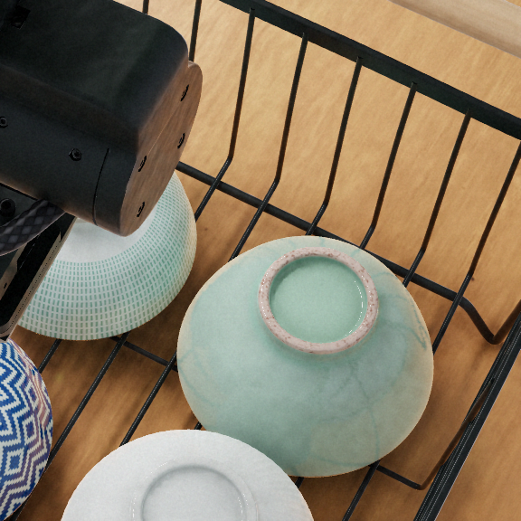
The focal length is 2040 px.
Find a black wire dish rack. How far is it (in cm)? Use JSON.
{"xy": [391, 68], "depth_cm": 87.8}
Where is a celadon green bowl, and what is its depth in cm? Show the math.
Position in the image: (336, 386)
Endpoints: (198, 293), (421, 415)
Apparent size = √((421 − 198)² + (415 − 293)²) = 254 px
True size ≈ 11.6 cm
Distance = focal length × true size ÷ apparent size = 2040 × 11.6 ÷ 254 = 93.2 cm
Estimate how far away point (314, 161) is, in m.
1.035
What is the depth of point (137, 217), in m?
0.621
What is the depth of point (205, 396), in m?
0.923
